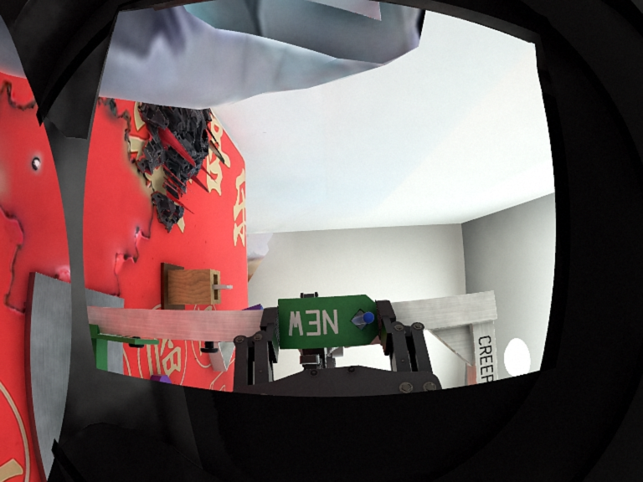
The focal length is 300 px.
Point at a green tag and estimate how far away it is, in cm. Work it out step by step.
Location: (307, 325)
Edge pixels: (278, 324), (377, 319)
Apparent span = sqrt((377 - 278)^2 + (324 - 319)^2) = 99 px
Real span: about 5.8 cm
Distance = focal length * real span / apparent span = 300 * 5.8 / 99 = 17.6 cm
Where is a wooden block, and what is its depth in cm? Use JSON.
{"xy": [197, 291], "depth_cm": 39.1}
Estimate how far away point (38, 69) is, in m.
0.008
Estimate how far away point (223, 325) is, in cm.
19.4
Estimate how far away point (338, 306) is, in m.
0.171
